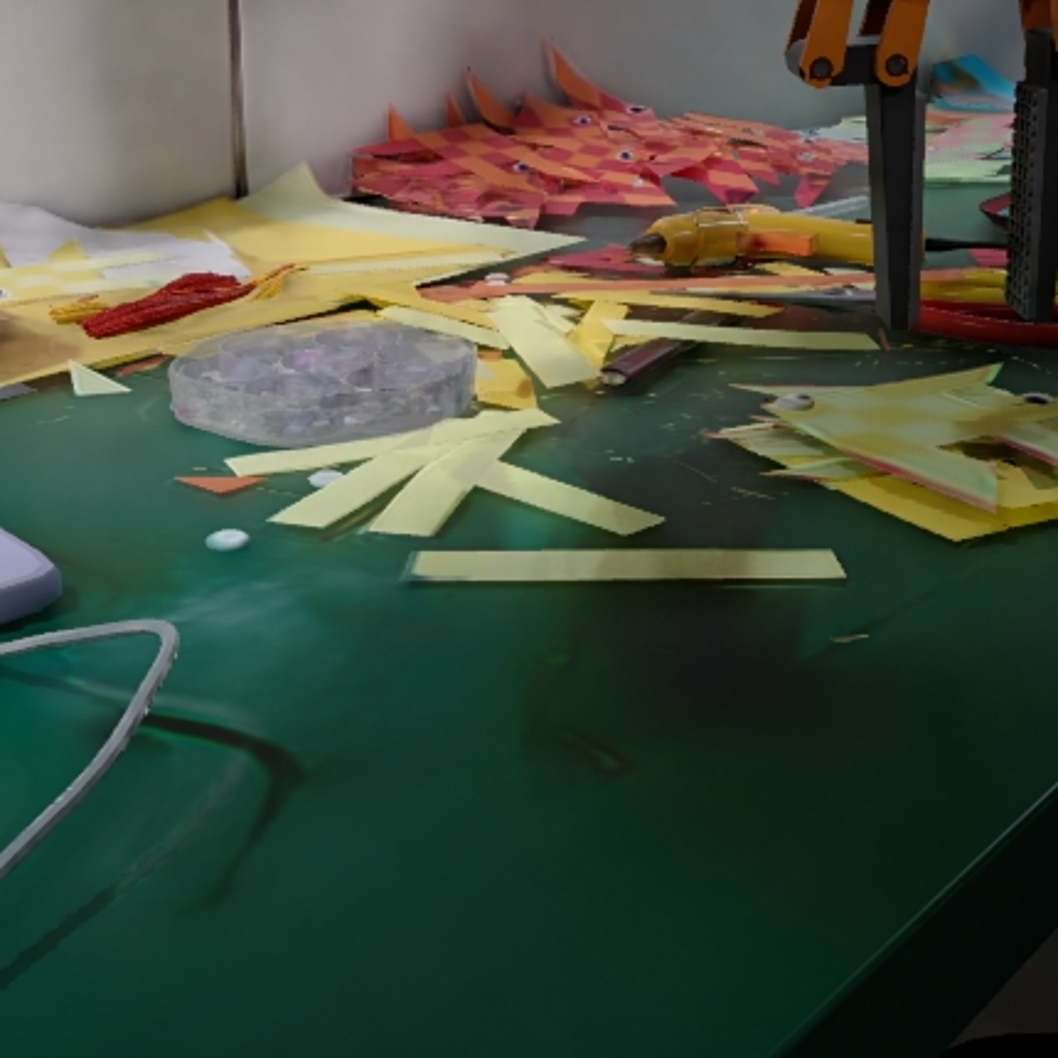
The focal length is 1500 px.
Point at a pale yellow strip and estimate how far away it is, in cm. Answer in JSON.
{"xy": [439, 564], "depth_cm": 36.9}
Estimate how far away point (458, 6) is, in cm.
96.2
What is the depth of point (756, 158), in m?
0.982
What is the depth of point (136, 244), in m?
0.769
